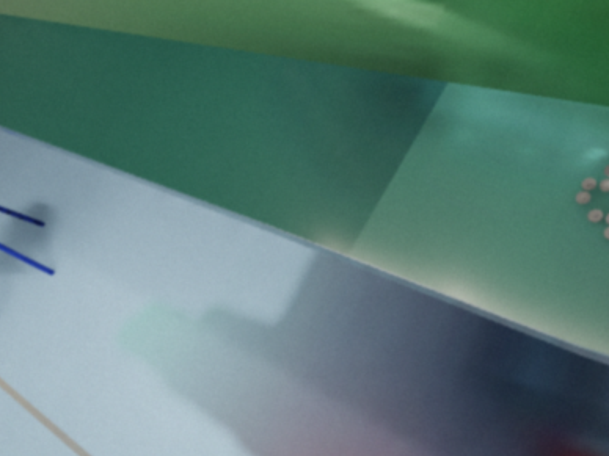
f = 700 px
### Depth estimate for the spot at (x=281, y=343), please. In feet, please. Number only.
6.8

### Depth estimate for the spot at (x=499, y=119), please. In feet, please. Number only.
3.7

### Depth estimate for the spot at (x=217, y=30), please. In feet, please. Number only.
5.5

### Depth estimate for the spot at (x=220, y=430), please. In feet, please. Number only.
6.6

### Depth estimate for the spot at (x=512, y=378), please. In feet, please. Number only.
5.4

